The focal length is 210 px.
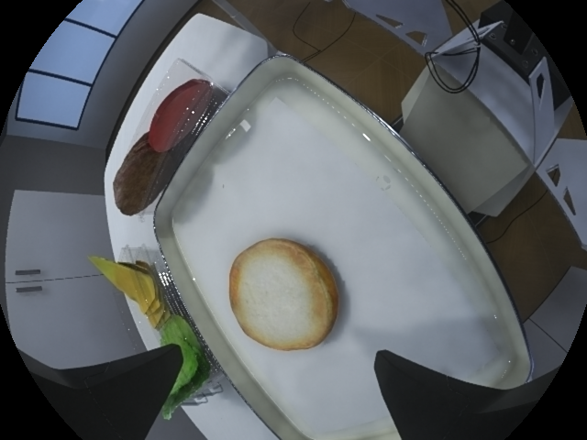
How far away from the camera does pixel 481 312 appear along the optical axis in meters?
0.10

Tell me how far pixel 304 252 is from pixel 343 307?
54 mm

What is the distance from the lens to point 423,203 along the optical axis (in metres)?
0.12

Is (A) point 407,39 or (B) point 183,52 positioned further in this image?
(B) point 183,52

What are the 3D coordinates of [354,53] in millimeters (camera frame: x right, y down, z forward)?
(360, -983, 932)

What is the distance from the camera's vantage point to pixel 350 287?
0.15 meters

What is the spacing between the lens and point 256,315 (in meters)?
0.16

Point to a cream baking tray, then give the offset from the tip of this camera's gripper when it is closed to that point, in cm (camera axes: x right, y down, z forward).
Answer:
[416, 201], offset (9.2, -7.4, 5.3)

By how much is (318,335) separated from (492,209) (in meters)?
0.82

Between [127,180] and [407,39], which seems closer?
[127,180]

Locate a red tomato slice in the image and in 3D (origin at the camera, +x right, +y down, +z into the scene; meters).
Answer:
(174, 112), at (-0.109, -0.099, 0.153)

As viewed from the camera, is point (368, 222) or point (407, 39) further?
point (407, 39)

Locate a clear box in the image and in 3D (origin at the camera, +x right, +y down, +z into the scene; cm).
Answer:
[182, 333], at (-11.5, 11.8, 17.6)

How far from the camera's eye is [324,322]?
0.439 feet

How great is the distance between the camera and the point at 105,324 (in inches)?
17.06

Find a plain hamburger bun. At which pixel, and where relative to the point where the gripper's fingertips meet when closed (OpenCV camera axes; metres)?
(284, 295), offset (0.001, -0.006, 0.075)

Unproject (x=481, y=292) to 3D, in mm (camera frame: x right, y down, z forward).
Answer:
(133, 52, 100)

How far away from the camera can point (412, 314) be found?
12.3cm

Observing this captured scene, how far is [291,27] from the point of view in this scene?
44.61 inches

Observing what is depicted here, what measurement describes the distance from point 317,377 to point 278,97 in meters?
0.27

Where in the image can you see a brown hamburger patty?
(125,199)

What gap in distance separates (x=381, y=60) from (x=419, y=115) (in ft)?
2.29
